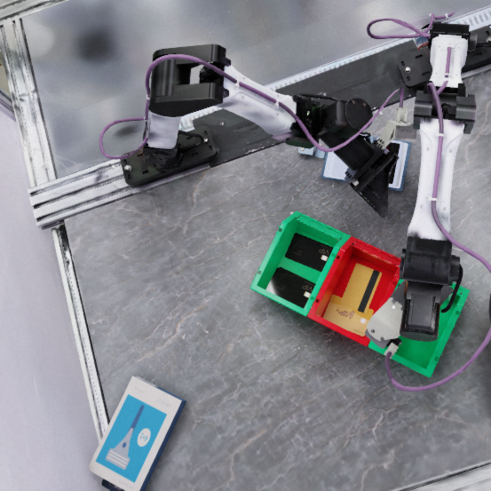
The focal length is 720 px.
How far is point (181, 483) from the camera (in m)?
1.353
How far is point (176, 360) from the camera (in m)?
1.415
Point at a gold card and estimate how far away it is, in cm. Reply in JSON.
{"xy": [365, 281], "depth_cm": 139.3}
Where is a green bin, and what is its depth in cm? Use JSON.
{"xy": [335, 241], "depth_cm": 140.9}
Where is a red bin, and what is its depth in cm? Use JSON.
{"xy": [370, 258], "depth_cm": 139.2}
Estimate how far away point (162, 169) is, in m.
1.487
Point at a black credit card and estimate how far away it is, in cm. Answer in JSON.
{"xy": [314, 258], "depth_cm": 142.1}
